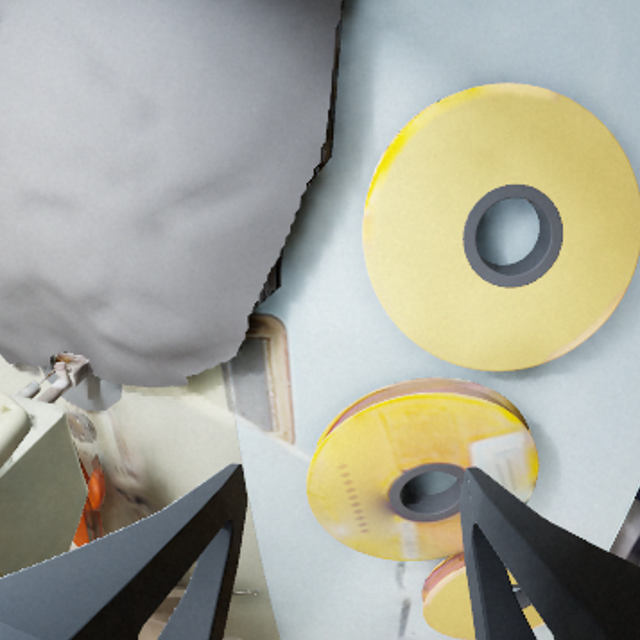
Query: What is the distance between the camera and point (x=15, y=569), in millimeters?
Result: 131
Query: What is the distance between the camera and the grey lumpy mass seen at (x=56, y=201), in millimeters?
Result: 175
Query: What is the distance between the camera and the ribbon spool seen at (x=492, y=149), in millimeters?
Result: 155
